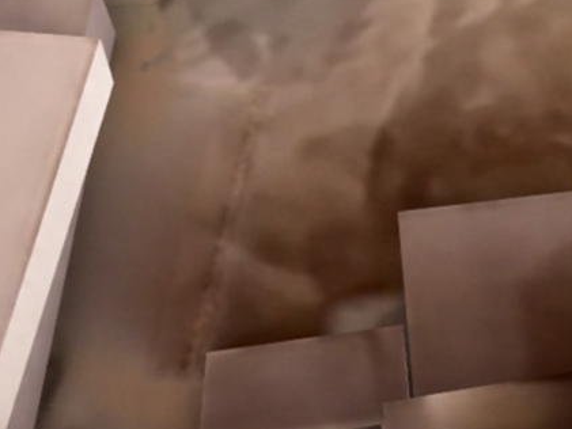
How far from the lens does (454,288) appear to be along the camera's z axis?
0.626m

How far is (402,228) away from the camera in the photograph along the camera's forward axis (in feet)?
2.086

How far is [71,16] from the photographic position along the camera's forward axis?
2.225 feet

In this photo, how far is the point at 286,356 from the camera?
24.40 inches

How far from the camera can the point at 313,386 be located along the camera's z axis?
0.615 m

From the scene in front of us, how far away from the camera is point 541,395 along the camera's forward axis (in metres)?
0.574

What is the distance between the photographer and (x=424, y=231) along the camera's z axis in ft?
2.083

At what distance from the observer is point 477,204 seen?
638 mm
